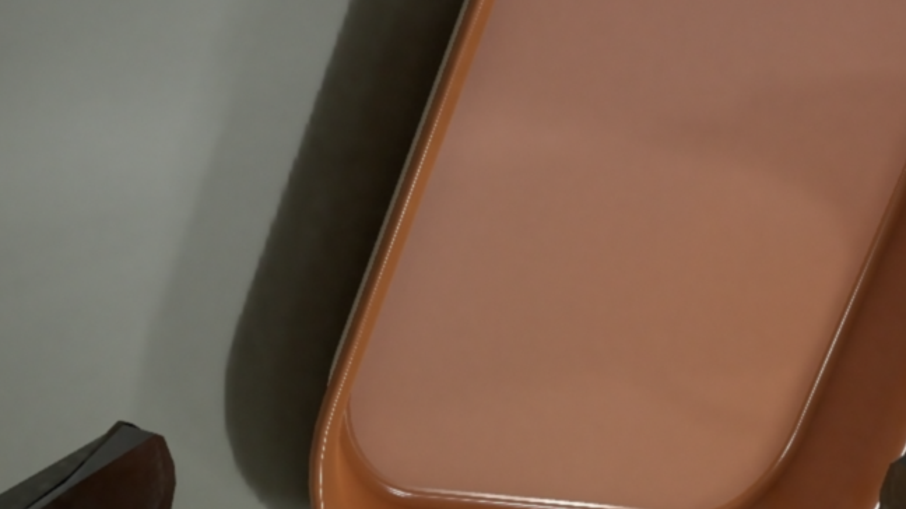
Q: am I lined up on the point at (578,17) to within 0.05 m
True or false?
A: False
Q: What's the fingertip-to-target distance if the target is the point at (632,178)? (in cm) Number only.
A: 21.5
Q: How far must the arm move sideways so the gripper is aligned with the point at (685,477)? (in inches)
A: 2.4 right
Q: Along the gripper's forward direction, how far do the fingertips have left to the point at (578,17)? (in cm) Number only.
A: 18.1
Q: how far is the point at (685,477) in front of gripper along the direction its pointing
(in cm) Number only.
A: 13.9
